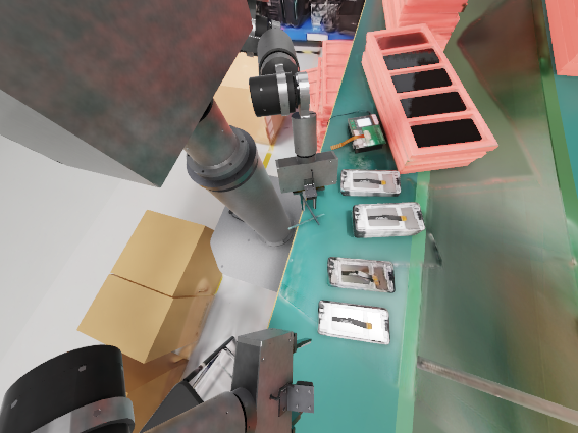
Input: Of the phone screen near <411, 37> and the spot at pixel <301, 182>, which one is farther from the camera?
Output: phone screen near <411, 37>
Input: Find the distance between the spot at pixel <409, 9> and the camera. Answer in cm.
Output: 63.8
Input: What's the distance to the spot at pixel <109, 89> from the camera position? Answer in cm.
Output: 16.6
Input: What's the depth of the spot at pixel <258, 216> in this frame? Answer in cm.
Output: 61.6
